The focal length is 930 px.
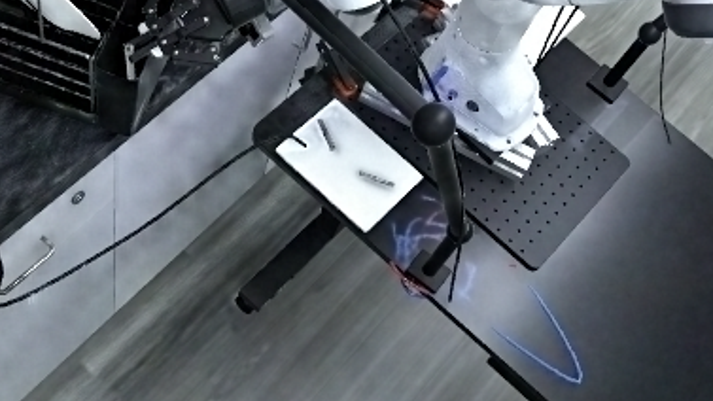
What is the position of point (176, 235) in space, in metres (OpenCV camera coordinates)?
(-0.380, 0.074, 1.961)

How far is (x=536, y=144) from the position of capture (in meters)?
1.578

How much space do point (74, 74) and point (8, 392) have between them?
28.84 inches

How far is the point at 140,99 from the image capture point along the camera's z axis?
4.173 ft

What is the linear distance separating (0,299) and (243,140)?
0.632 m

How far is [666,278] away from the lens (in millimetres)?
1580

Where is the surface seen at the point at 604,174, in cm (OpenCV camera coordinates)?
(42.7, -4.3, 163.1)

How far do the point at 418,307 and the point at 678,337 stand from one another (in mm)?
839

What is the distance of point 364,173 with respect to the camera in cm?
152.5

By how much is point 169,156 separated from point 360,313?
808 mm

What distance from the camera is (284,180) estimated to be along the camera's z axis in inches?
92.79

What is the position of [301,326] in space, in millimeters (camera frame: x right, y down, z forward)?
(-130, 297, 2190)

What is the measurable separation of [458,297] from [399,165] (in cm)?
24.3

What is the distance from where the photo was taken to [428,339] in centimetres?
225.0

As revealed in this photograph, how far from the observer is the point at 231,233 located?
225.7 centimetres

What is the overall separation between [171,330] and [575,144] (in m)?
1.010

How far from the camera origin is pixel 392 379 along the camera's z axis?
2.183 meters

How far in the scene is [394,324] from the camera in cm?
224.8
